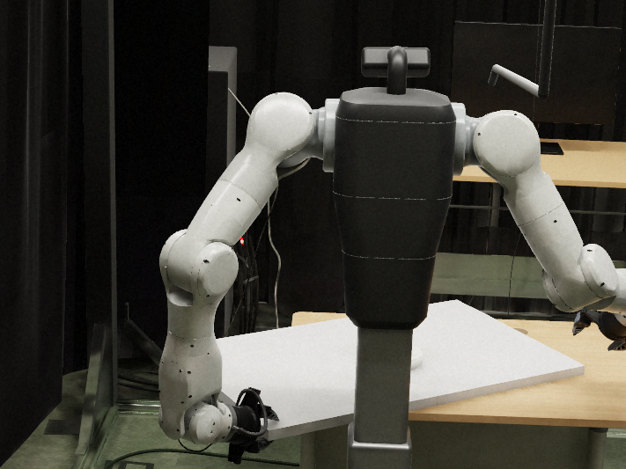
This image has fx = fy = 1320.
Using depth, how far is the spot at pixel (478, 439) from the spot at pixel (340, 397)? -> Approximately 0.62 metres.
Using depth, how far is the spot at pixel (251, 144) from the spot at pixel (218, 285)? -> Approximately 0.26 metres.
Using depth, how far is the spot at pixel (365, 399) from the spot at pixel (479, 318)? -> Approximately 0.88 metres.
